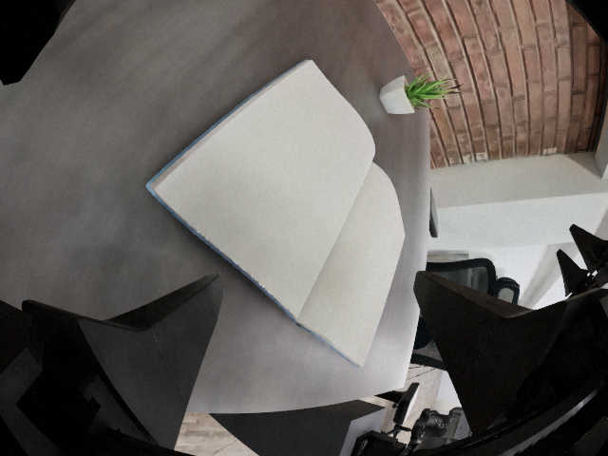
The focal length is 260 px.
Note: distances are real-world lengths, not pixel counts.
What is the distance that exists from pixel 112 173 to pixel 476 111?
970mm

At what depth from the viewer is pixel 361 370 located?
290mm

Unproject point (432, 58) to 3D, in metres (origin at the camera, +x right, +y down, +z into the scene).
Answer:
(0.380, -0.500, 0.574)

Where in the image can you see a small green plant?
[410,97]

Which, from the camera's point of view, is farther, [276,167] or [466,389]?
[276,167]

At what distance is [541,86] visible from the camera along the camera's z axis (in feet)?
1.531

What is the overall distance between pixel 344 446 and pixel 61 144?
1.402 ft

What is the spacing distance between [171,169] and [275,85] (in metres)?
0.117

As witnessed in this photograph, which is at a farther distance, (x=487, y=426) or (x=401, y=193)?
(x=401, y=193)

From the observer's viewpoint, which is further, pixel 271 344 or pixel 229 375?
pixel 271 344

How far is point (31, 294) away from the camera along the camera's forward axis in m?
0.069

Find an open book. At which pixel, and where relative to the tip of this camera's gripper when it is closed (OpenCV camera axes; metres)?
(272, 212), offset (-0.028, -0.035, 0.058)

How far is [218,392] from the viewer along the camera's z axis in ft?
0.471

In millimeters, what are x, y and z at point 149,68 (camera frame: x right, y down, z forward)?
(-96, -99, 118)

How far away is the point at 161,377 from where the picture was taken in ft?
0.185

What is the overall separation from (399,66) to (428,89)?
0.820 ft

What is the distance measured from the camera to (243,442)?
1.136 feet

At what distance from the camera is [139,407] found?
4.5 centimetres

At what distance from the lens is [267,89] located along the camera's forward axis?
184mm
